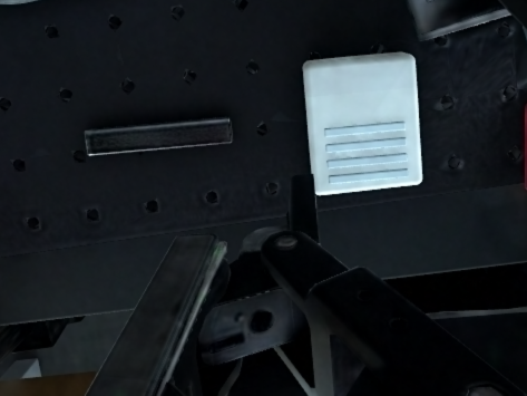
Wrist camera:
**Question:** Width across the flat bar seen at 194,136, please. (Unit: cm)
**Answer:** approximately 1.1 centimetres

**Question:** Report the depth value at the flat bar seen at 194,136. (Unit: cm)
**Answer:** approximately 21.7 centimetres

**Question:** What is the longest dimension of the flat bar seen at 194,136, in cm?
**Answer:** approximately 5.9 centimetres

